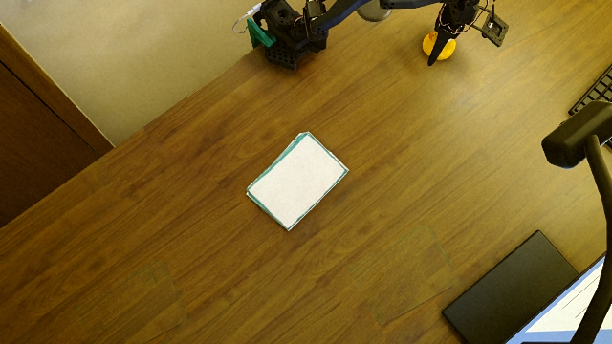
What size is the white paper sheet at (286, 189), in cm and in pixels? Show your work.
True span ~ 15.1 cm
Edge pixels: (265, 212), (326, 149)
Span in pixels = sqrt((326 - 265)**2 + (212 - 149)**2) = 88 px
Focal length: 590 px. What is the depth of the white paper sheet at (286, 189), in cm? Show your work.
Depth = focal length * true span / span in pixels = 590 * 15.1 / 88 = 101.2 cm
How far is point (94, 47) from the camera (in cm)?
156.2
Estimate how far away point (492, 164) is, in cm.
101.8
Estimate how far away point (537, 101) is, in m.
1.052
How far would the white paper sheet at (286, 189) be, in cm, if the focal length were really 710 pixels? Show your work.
Depth = focal length * true span / span in pixels = 710 * 15.1 / 88 = 121.8 cm
